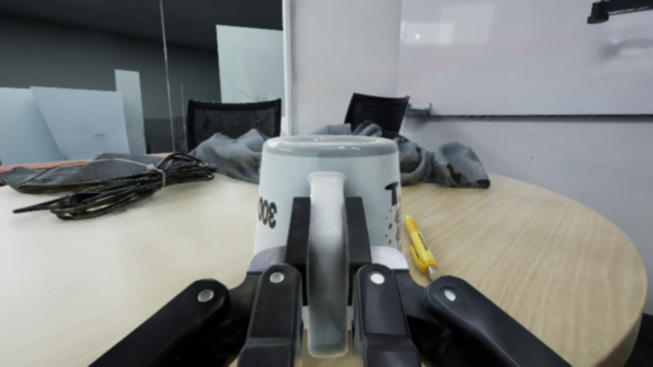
**How big is the depth gap between the black coiled cable at (x=157, y=178) and the surface at (x=330, y=366) in cm? Round it. Number only.**
31

**Roughly how much farther back than the yellow pen at (x=426, y=260) is the surface at (x=334, y=132) in cm? Round it. Number only.**
32

**Does the surface at (x=113, y=255) or the surface at (x=337, y=107) sit farther from the camera?**
surface at (x=337, y=107)

**Is the surface at (x=457, y=271) nearer the camera than the surface at (x=329, y=279), or is it the reverse?**
surface at (x=329, y=279)

**what depth is the surface at (x=451, y=83) at
(in cm) Round it. Number only.**
156

**how far apart the surface at (x=329, y=279) and the yellow pen at (x=426, y=260)
(in cm) Round it. Number only.**
15

